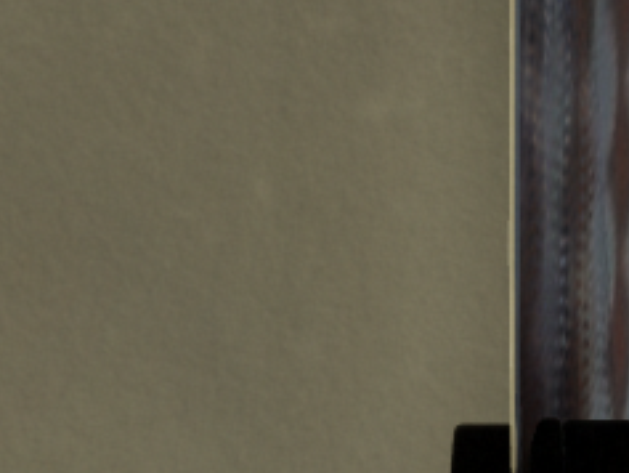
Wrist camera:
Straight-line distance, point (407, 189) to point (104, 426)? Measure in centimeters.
3.0 cm
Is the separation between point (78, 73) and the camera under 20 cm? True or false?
true
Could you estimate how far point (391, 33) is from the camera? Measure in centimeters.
13.3 cm
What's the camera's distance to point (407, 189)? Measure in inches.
5.3 in
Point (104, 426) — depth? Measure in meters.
0.130 m
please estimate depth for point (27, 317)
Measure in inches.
5.0 in
